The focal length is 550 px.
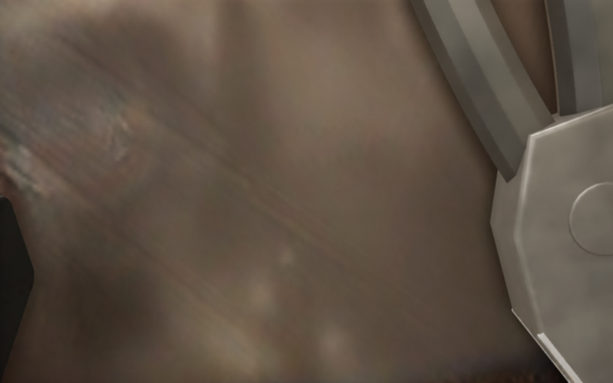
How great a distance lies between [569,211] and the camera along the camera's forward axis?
7.2cm

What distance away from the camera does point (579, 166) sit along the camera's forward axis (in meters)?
0.071

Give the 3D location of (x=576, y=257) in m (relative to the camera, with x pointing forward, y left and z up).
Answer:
(0.072, -0.035, -0.009)

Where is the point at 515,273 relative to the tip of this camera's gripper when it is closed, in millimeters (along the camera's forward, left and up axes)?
(1, -19, -5)

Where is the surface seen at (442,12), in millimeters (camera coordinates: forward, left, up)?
(70, -17, 23)

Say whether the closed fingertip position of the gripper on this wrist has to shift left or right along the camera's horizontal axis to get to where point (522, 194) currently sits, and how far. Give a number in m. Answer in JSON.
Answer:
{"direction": "right", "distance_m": 0.018}

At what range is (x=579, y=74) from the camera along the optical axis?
7.1cm

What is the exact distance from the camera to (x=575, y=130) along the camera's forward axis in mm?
70

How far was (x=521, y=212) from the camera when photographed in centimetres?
7.2

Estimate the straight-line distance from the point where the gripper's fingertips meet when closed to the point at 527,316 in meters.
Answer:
0.024

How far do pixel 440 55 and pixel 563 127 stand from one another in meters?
0.018

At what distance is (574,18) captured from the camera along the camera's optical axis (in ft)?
0.231

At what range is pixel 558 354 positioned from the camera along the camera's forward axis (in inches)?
2.91

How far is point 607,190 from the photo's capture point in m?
0.071

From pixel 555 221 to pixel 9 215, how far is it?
0.234 feet

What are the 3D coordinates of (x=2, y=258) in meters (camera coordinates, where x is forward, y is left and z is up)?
(0.070, 0.039, -0.009)

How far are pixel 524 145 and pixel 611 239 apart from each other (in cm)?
1.7

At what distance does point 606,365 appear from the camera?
0.074 m
